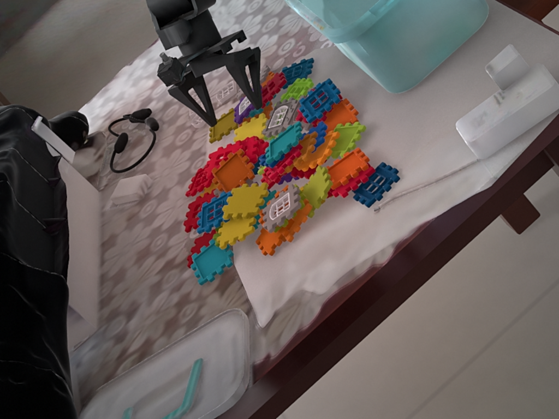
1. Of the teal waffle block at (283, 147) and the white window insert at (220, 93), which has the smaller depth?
The teal waffle block
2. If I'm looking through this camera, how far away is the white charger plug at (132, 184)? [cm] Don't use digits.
Two hundred six centimetres
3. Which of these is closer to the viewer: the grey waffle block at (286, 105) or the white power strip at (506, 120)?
The white power strip
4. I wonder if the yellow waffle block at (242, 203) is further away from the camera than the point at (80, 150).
No
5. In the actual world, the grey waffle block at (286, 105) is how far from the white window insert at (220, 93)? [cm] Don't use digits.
Twenty-two centimetres
